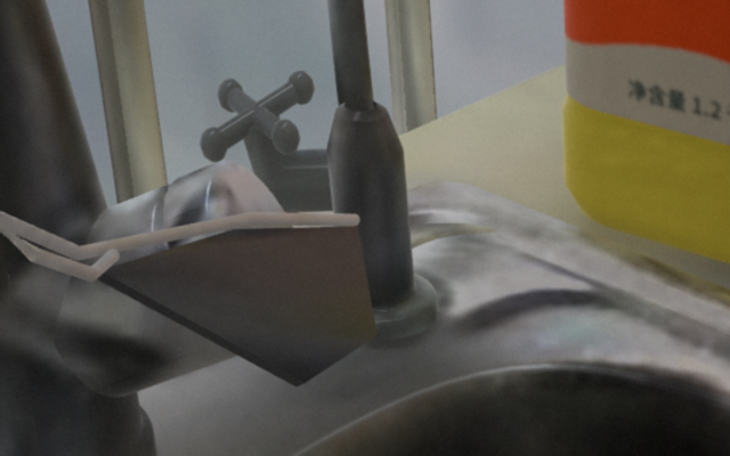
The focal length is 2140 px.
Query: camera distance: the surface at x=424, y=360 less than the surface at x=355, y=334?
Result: No
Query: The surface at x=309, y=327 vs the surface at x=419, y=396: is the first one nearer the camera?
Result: Yes
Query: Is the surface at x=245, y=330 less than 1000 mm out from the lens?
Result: Yes
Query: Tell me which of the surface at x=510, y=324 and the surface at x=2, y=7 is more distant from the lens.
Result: Looks like the surface at x=510, y=324.
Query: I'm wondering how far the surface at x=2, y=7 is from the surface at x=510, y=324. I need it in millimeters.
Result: It's about 177 mm.
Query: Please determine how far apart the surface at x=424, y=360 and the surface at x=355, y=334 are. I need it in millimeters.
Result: About 102 mm.
